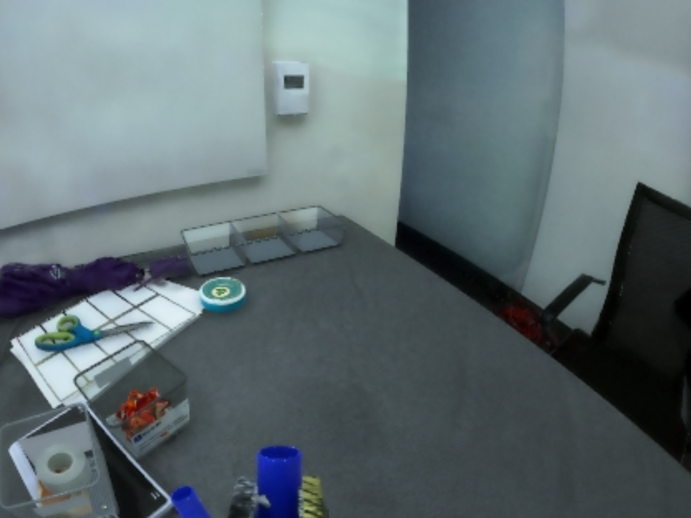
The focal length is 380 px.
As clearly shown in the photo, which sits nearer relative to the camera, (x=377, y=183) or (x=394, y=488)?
(x=394, y=488)

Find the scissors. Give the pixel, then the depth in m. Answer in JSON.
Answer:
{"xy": [78, 332], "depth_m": 0.466}

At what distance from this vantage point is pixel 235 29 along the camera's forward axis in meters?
0.636

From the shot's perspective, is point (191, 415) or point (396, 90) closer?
point (191, 415)

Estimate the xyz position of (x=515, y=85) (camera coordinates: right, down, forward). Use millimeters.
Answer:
(873, -855, 1627)

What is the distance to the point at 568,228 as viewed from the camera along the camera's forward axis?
157.5 centimetres

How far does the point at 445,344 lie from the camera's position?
54.3 centimetres

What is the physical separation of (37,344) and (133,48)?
1.820 feet

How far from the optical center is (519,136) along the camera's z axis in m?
1.704

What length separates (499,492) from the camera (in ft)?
1.066

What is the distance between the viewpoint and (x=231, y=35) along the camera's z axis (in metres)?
0.639

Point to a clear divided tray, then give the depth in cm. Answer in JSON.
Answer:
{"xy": [254, 246], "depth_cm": 69.8}

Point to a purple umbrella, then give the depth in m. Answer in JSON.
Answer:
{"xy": [19, 288], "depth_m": 0.471}

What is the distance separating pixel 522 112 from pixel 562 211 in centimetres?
51.4

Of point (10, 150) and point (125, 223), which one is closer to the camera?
point (10, 150)

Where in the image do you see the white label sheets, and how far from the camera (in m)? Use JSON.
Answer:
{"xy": [52, 384], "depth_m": 0.379}

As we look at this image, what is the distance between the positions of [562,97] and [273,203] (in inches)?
56.50

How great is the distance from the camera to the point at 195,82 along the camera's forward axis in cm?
64.3

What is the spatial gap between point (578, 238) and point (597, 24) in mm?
962

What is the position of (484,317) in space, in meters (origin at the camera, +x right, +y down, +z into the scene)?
(0.238, 0.097, 0.609)

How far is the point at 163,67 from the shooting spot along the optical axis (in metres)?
0.597

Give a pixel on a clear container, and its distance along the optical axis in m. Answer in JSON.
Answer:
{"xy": [110, 372], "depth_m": 0.355}
